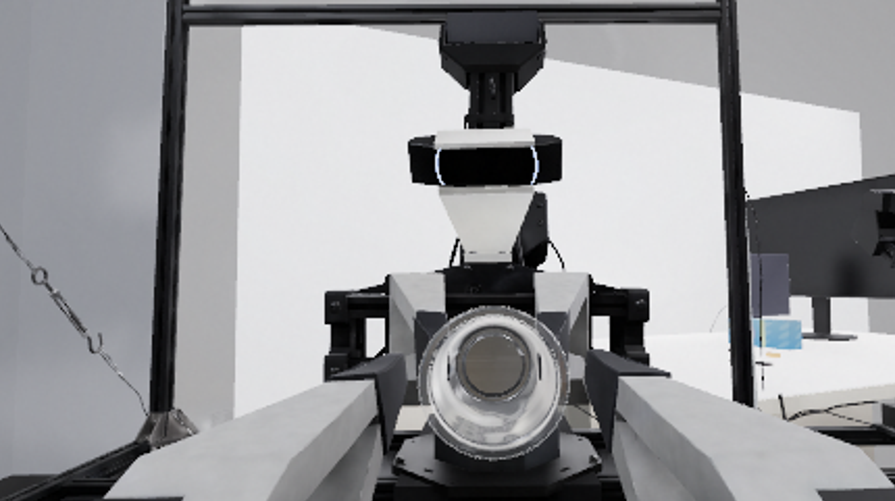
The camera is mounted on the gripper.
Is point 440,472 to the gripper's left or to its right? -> left
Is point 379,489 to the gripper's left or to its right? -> left
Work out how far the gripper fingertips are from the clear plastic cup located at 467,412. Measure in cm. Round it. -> 2
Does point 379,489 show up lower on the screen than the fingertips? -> yes
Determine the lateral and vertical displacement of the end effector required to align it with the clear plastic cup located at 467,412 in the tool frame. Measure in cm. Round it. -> 1 left, 2 down
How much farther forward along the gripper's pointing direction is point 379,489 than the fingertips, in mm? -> 256
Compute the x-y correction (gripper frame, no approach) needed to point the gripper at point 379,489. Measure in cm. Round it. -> 11 left, 30 down
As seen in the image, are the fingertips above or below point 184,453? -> above
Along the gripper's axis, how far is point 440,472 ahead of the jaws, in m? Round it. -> 0.25
